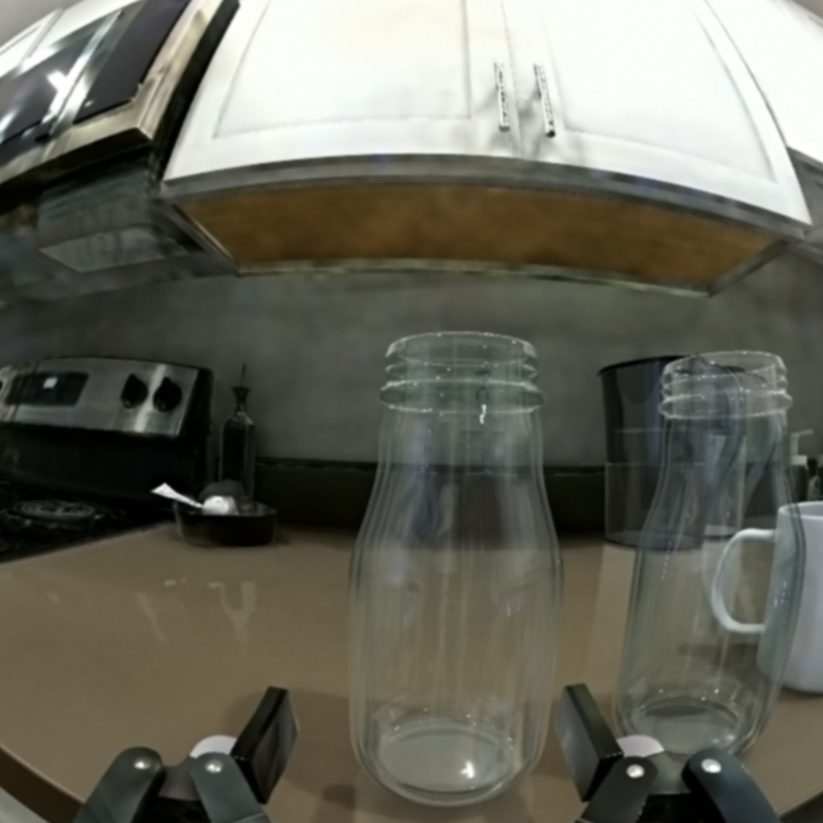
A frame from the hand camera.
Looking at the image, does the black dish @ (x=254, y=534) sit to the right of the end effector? No
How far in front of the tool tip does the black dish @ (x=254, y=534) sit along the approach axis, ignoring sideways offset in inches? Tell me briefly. About 14.3 inches.
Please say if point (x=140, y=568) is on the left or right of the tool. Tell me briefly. Left.
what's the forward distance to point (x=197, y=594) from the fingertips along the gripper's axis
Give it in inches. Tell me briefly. Around 7.0 inches to go.
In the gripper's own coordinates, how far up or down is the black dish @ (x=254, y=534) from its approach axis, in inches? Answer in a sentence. Go 2.4 inches down.
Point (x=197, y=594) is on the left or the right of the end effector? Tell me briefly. Left, I think.
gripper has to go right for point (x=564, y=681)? Yes
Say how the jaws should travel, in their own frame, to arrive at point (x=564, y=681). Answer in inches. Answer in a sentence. Shift 3.1 inches right, 2.3 inches down and 2.9 inches forward.
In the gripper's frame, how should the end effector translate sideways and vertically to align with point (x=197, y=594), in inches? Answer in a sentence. To center point (x=197, y=594) on the tool axis, the gripper moves 7.6 inches left and 2.4 inches down.
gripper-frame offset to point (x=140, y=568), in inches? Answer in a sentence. Using the gripper's own axes, the move from the fingertips to point (x=140, y=568) is 11.0 inches left, 2.4 inches down and 8.3 inches forward.
